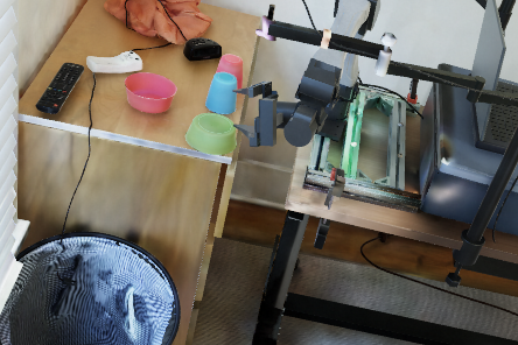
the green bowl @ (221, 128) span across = 0.4 feet
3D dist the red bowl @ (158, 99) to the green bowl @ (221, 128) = 0.5 feet
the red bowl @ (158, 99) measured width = 0.4 feet
